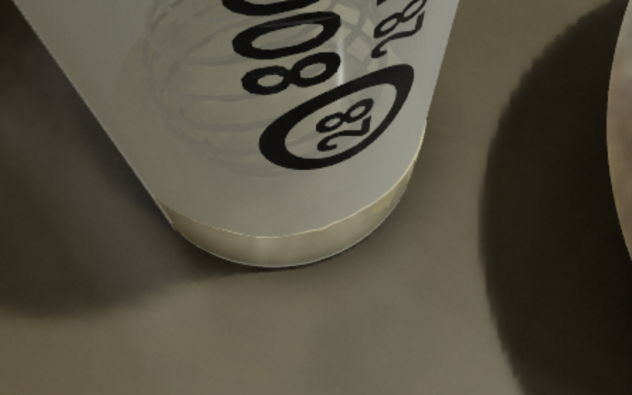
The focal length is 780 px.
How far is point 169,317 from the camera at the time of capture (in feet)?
0.599

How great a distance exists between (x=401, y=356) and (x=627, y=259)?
5.8 cm

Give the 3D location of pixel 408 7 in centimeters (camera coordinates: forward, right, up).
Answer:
(10.1, 1.2, 2.5)

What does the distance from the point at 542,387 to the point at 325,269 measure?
2.15 inches

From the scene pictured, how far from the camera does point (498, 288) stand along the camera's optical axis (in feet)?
0.597

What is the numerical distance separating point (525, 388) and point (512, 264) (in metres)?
0.028

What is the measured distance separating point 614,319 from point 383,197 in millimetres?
60

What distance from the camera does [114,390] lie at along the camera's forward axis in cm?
17.7

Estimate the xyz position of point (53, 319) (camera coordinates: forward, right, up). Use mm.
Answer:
(184, -61, -28)

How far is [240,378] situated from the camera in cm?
17.6

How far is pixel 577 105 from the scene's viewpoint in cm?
20.1

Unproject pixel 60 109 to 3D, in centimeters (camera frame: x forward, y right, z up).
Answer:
(20.7, -6.8, 2.3)

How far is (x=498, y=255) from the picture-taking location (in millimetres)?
185

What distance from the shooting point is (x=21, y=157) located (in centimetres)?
20.1

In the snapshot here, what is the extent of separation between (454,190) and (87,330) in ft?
0.305

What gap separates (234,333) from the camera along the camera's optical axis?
0.592ft

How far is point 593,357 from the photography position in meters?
0.175
